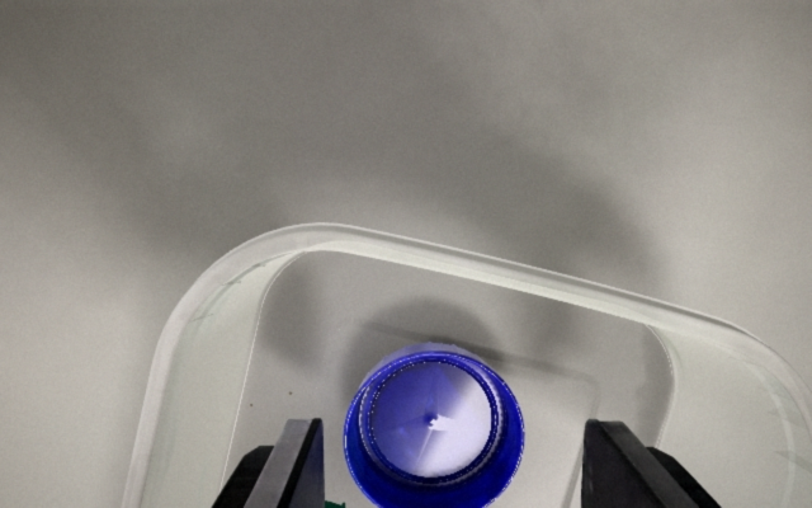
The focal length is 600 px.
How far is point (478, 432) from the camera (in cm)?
14.8
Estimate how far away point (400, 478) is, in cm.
14.9
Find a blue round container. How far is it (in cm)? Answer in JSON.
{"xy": [411, 451], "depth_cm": 14.9}
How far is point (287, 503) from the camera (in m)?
0.084
